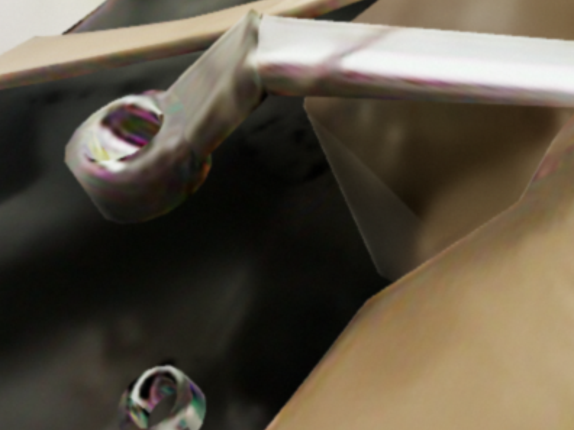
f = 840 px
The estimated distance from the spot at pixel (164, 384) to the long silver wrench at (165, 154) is 0.086 m.
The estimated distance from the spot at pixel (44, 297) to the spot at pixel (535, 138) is 0.137 m.
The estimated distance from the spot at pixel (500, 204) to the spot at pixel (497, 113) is 0.017 m.
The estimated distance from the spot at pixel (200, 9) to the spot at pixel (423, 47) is 0.134 m.
